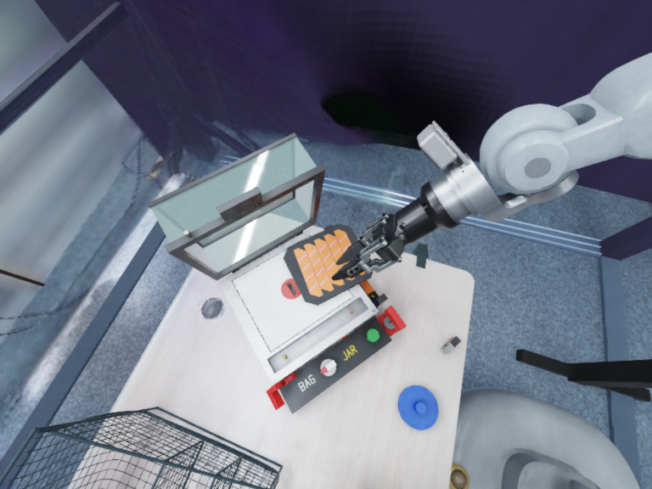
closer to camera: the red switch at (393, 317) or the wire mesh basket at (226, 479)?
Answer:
The wire mesh basket.
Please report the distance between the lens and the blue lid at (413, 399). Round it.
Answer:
20 in.
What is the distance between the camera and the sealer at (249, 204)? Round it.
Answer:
13 in.
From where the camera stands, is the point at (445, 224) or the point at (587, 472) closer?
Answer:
The point at (445, 224).
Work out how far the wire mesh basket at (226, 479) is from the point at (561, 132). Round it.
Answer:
22 in.
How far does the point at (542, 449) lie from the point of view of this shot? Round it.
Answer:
32 in.
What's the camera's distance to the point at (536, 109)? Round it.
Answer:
12 in.
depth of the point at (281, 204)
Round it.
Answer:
22 in.
